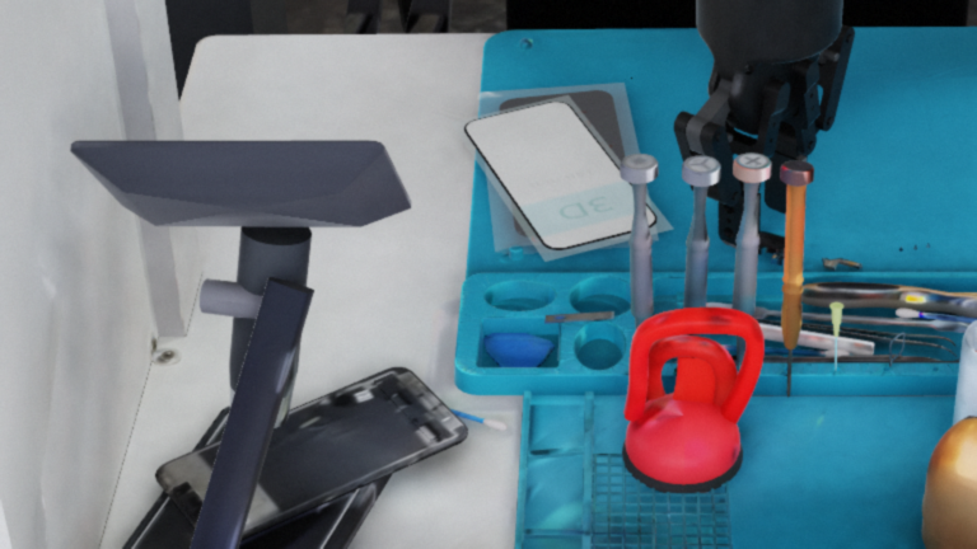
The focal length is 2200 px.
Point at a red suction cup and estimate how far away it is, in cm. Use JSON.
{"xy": [693, 451], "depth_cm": 105.3}
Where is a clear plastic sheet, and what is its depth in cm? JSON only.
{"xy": [607, 99], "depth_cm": 133.3}
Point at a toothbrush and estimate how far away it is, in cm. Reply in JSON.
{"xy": [900, 299], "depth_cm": 116.1}
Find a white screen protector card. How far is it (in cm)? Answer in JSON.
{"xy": [552, 196], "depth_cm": 124.9}
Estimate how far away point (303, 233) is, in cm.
99.1
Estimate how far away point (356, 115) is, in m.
1.351
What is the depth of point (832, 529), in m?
1.037
